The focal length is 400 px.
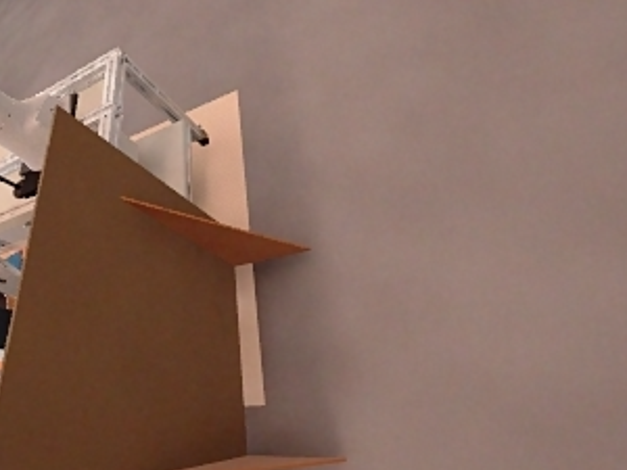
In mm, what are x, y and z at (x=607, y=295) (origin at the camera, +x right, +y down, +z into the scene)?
(504, 94, 953)

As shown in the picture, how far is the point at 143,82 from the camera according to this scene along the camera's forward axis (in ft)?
3.31

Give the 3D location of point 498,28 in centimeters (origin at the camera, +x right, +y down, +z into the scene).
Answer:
(45.1, -57.6, 119.6)

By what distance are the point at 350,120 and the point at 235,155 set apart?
389 millimetres

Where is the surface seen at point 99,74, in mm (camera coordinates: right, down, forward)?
(-615, -466, 953)

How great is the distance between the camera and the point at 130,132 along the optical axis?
1539 mm

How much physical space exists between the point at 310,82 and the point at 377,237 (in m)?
0.59

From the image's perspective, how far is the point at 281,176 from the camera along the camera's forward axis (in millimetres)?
1243

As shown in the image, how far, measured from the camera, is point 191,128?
4.077ft

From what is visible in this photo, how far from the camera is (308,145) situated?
4.104ft

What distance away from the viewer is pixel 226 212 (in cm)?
125.8

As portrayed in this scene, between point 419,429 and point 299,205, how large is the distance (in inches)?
23.35

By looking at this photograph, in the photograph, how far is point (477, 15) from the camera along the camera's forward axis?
1.23 m

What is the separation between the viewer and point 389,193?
1.13 meters

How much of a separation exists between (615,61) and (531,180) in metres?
0.33

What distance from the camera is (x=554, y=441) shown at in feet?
2.96
